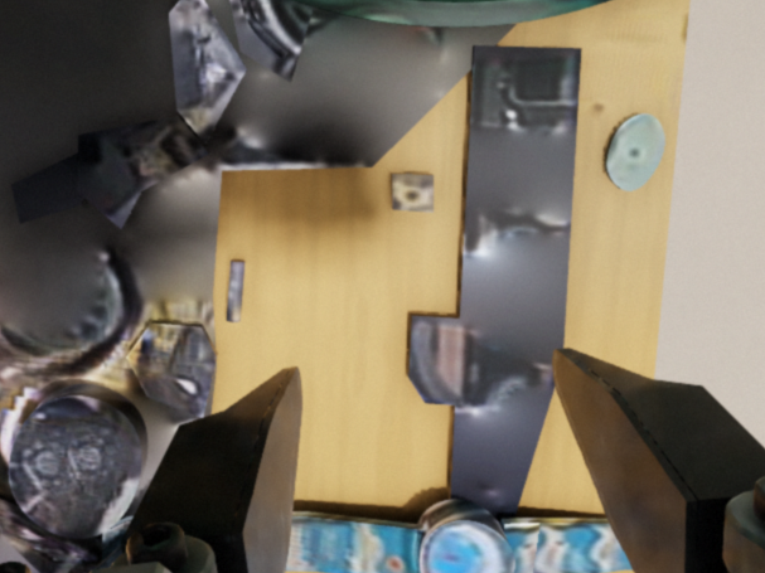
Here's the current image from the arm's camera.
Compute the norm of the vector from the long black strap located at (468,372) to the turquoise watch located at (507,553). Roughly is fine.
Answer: About 5 cm.
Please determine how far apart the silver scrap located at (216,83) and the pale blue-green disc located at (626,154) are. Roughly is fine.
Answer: About 11 cm.
